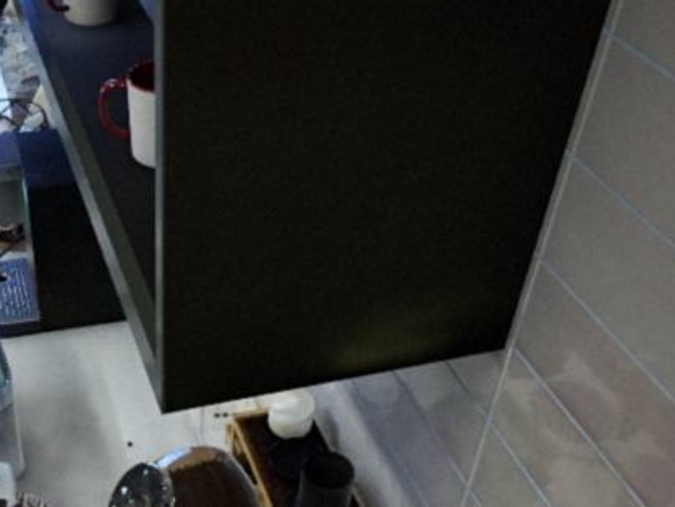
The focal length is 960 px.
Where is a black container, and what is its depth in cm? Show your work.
Location: (313, 504)
Edges: (299, 491), (350, 493)
Span in the image = √((350 − 299)² + (493 − 491)²) = 51 px
Physical span ≈ 6.6 cm
Distance from the camera = focal length × physical span ÷ span in the image = 960 × 6.6 ÷ 51 = 124.2 cm
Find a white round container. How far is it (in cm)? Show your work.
Location: (295, 417)
Edges: (269, 413), (314, 413)
Span in the image = 314 − 269 = 45 px
Physical span ≈ 6.4 cm
Distance from the camera = focal length × physical span ÷ span in the image = 960 × 6.4 ÷ 45 = 136.5 cm
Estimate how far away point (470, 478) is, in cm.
104.2
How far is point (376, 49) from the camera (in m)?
0.679
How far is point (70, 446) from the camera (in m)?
1.634
